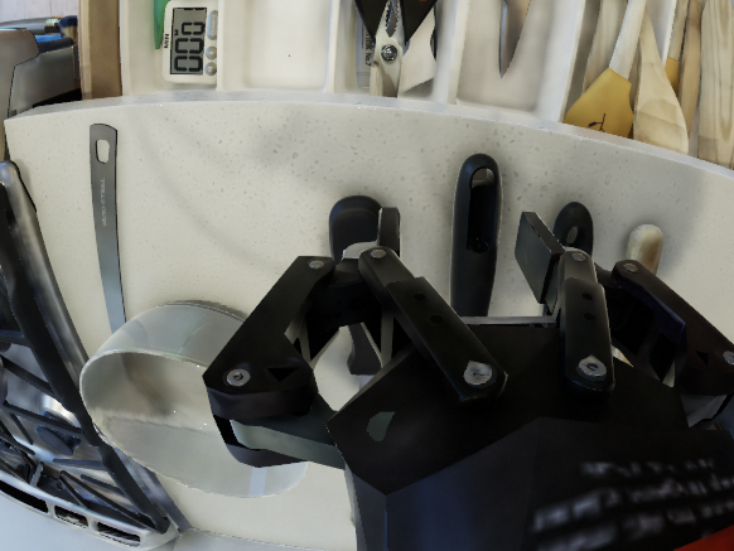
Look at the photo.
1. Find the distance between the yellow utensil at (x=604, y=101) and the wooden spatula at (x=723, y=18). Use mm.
184
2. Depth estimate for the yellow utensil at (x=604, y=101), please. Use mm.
266
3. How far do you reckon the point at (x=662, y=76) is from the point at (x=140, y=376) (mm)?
519
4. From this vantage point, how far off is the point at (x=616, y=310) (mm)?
118
